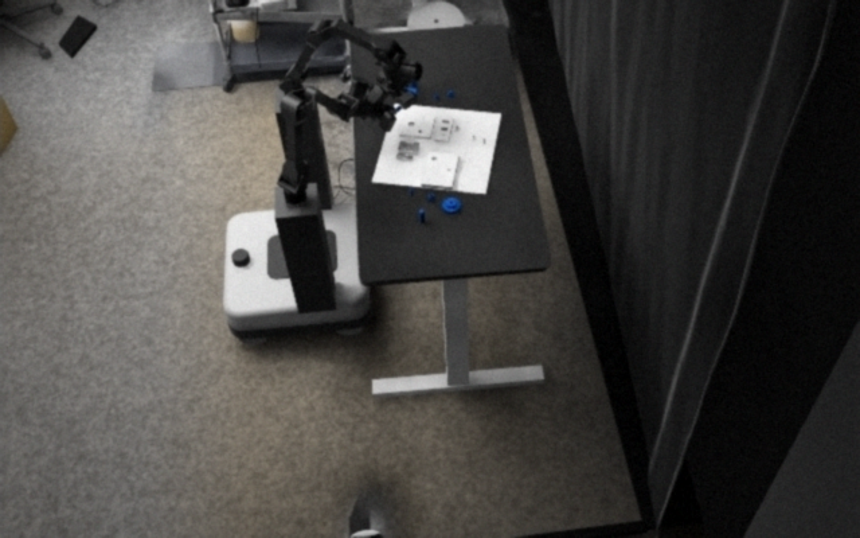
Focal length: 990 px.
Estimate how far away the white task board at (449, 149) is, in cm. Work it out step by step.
True size ≈ 38.2 cm
Opposite edges: (383, 142), (493, 154)
Size in the image = √((493 − 383)² + (154 − 142)²) = 111 px
Distance = focal length × true size ÷ size in the image = 990 × 38.2 ÷ 111 = 340.7 cm
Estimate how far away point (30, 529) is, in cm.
341.1
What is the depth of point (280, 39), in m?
4.84
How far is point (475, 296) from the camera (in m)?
3.94
